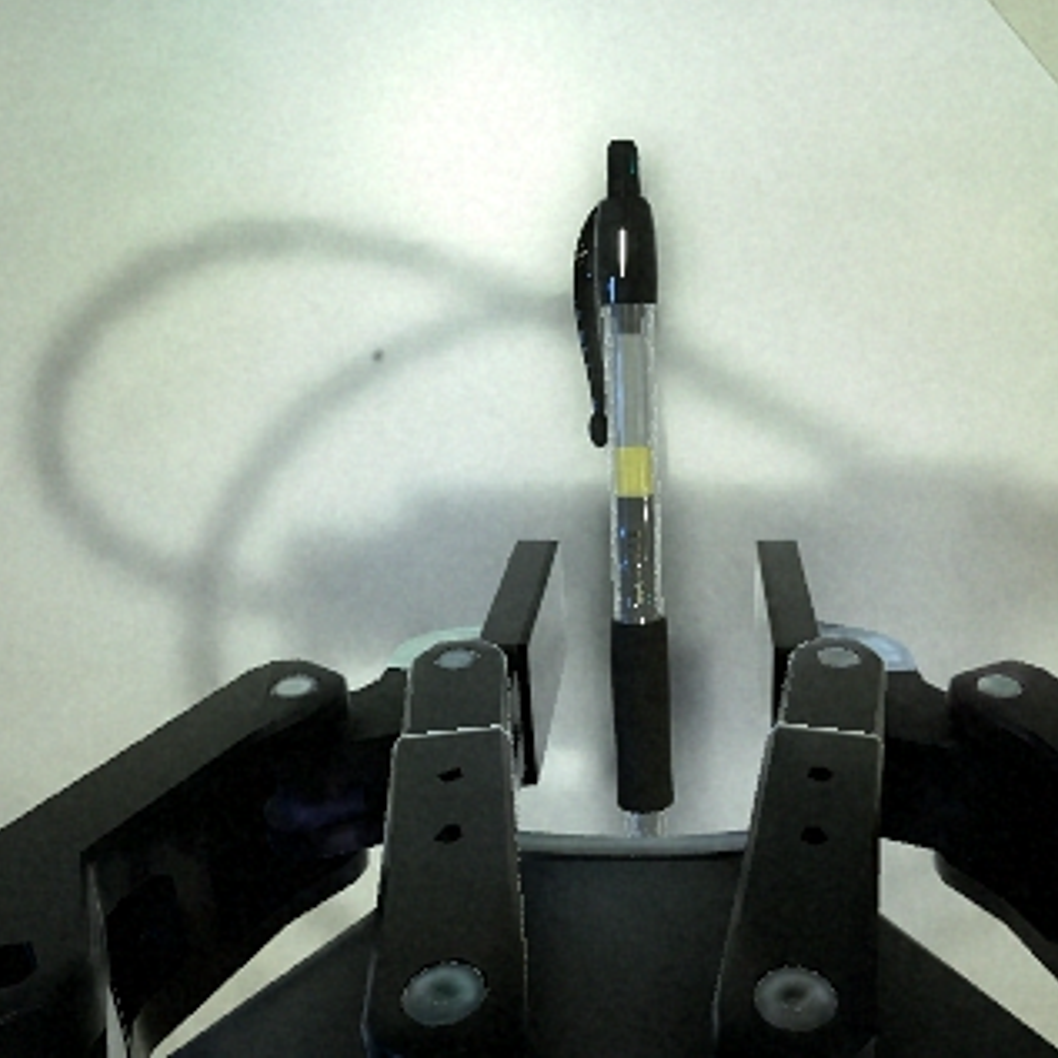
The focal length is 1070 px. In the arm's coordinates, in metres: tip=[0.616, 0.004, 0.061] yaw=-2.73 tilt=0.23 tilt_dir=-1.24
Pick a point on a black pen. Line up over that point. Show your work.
Black pen: at (622, 378)
Spot straight below the gripper: (659, 567)
Error right in the picture ≈ -0.007 m
Error up in the picture ≈ 0.035 m
Picture right, in the arm's axes = (cos(yaw), sin(yaw)) = (cos(-2.73), sin(-2.73)) = (-0.916, -0.400)
Picture up, in the arm's axes = (-sin(yaw), cos(yaw)) = (0.400, -0.916)
Move = error right * picture right + error up * picture up = -0.007 * (-0.916, -0.400) + 0.035 * (0.400, -0.916) = (0.020, -0.029) m
New position = tip + move = (0.616, 0.004) + (0.020, -0.029) = (0.636, -0.025) m
Distance to move = sqrt(0.020^2 + (-0.029)^2) = 0.035 m
Lined up already (within 0.02 m)? 0.035 >= 0.02, so no
